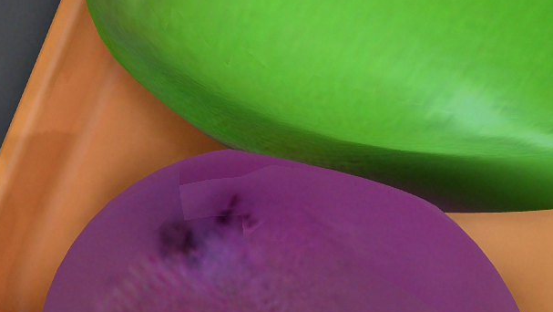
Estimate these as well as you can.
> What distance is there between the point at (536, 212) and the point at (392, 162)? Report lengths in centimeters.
5.4
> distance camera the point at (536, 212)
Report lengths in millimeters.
142
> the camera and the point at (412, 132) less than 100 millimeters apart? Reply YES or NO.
YES
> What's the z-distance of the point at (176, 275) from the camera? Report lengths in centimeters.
9.0
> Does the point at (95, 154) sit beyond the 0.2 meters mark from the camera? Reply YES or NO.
NO
